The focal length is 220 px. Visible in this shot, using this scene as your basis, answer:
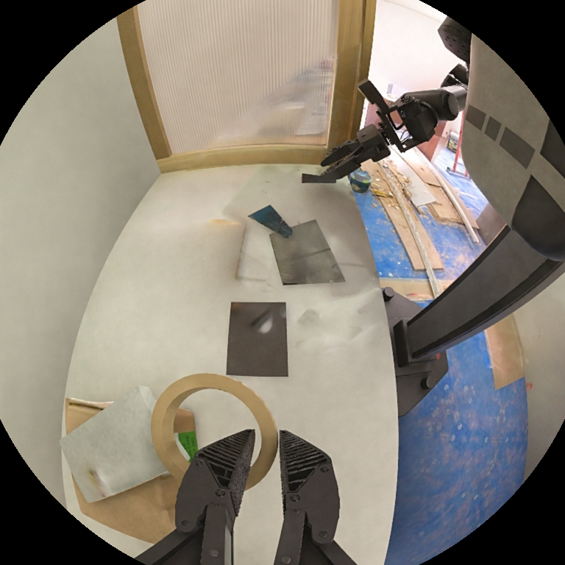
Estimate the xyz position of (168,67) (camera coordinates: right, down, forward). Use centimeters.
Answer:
(-27.5, -51.7, 27.8)

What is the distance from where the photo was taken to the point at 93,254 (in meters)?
0.327

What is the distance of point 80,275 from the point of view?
0.295 metres

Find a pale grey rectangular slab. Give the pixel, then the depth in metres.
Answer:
(114, 442), 0.130 metres

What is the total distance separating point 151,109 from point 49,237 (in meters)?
0.407

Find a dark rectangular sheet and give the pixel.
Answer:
(259, 333)

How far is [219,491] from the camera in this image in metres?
0.061

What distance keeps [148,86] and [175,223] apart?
38.9 centimetres

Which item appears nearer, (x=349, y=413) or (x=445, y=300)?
(x=349, y=413)

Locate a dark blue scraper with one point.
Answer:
[265,215]

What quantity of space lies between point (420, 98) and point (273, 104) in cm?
34.5

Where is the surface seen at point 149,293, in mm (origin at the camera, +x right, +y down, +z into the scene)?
(-232, 19, 328)

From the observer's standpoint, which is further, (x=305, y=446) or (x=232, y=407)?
(x=232, y=407)

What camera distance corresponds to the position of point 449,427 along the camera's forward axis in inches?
30.35

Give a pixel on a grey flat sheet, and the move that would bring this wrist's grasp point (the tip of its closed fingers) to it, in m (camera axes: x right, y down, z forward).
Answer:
[306,257], offset (0.051, -0.152, 0.228)

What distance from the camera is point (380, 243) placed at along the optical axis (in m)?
1.439

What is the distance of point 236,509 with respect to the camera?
0.207 ft

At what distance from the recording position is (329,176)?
42.0 centimetres

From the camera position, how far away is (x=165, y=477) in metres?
0.142

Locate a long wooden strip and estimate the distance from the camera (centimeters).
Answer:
(406, 230), 149.5 centimeters

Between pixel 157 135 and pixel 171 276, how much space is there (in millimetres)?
433

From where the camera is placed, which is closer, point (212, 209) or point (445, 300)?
point (212, 209)
